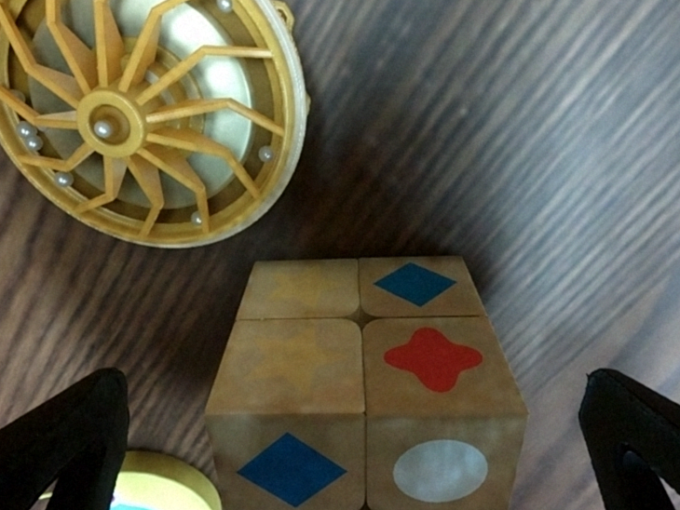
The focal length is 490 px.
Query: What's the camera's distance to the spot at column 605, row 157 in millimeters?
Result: Somewhere near 105 mm.
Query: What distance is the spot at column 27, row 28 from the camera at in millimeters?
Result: I'd estimate 75 mm.
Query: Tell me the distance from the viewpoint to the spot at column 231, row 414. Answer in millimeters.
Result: I'd estimate 74 mm.
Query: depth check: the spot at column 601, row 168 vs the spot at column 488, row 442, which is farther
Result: The spot at column 601, row 168, I'd say.
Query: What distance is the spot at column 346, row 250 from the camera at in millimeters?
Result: It's about 116 mm away.
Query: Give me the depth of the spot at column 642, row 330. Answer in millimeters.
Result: Approximately 126 mm.
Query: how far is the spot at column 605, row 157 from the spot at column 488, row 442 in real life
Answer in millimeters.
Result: Estimated: 67 mm.
